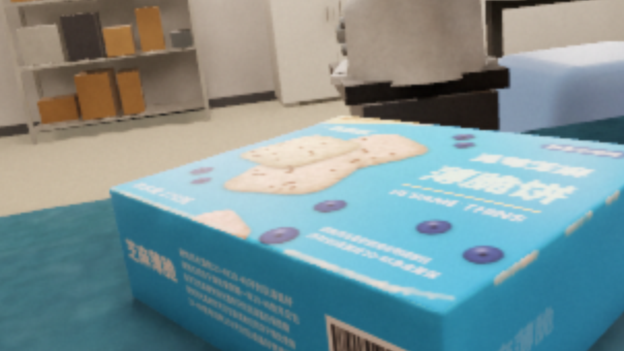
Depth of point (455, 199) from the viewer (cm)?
19.4

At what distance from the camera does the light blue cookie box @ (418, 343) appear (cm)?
14.1

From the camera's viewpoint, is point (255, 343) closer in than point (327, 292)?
No

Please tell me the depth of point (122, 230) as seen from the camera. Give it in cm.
25.1

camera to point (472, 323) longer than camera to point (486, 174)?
No

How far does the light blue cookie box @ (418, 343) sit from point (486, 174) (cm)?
9.0

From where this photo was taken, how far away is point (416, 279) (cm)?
14.8

